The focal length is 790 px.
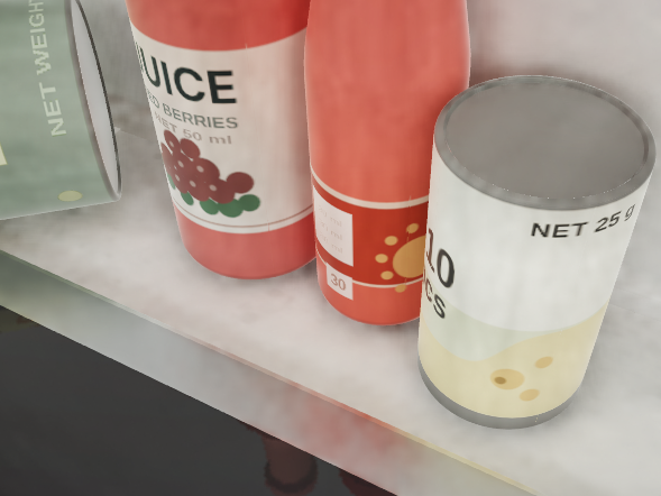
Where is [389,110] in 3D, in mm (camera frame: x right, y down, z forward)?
(8, -19, 110)

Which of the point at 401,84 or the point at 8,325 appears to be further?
the point at 8,325

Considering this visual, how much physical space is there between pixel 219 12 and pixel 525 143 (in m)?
0.047

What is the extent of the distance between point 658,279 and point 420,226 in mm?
51

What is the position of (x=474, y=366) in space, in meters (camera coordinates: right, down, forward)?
(0.022, 0.018, 0.118)

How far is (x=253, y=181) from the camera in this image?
0.443 ft

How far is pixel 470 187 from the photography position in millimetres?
98

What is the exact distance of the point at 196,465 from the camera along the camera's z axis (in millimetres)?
119

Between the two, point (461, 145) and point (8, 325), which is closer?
point (461, 145)

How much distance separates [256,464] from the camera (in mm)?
119

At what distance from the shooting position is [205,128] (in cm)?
12.8

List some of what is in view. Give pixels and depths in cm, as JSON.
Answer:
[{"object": "small food can", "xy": [521, 249], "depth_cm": 9.9}]

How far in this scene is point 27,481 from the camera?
0.388ft

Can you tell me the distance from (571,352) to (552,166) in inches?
1.24

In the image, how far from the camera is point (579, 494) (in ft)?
0.388

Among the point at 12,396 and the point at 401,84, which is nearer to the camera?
the point at 401,84

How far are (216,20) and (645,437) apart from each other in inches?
3.67

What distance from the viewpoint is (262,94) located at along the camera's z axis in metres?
0.124
